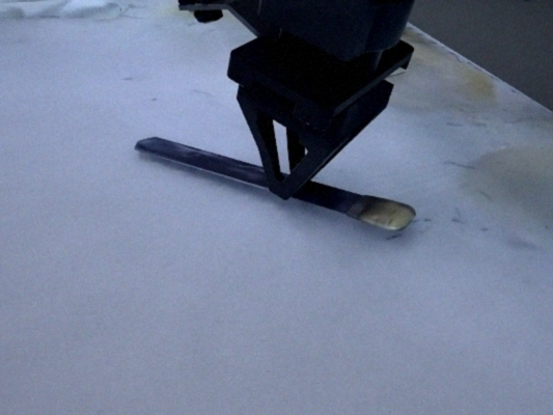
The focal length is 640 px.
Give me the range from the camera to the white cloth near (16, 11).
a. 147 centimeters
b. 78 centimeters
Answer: b
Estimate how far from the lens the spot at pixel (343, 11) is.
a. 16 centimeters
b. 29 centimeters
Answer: b
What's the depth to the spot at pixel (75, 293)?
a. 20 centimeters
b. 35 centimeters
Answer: b
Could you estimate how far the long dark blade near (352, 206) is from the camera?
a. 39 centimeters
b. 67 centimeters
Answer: a
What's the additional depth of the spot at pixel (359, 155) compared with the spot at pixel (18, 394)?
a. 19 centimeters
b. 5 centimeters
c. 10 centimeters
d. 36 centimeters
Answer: a
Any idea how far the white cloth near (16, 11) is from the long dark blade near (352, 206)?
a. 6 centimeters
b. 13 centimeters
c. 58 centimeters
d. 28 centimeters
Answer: c
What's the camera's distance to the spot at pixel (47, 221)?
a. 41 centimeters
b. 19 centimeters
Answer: a
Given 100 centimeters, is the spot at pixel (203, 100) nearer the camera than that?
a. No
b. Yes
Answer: b
